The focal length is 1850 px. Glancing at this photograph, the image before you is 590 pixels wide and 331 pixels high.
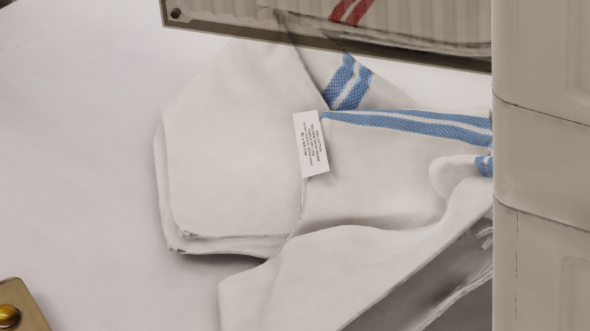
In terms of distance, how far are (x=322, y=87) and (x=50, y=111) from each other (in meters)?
0.239

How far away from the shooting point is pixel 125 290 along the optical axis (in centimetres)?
124.9

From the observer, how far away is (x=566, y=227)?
868 millimetres

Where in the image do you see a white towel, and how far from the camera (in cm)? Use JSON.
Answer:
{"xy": [310, 290], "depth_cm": 115.3}

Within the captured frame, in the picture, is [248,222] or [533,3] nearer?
[533,3]

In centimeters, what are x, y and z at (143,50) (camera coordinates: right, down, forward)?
(-11.9, -9.1, 146.1)

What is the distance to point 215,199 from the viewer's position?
1.287 m

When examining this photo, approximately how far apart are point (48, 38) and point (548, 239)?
69.6 cm

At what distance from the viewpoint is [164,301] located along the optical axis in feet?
4.061

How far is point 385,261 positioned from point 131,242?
0.748 feet

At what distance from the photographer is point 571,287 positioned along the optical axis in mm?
894

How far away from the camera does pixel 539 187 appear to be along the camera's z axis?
86.2 centimetres

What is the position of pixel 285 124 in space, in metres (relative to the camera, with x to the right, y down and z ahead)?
(-0.007, -0.029, 1.296)

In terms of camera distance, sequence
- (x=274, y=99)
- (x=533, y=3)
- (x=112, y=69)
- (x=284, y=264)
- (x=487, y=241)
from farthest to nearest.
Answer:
(x=112, y=69) > (x=274, y=99) > (x=284, y=264) > (x=487, y=241) > (x=533, y=3)

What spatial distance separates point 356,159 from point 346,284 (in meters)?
0.145

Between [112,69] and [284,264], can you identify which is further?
[112,69]

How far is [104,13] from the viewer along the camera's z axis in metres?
1.504

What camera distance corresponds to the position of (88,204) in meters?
1.320
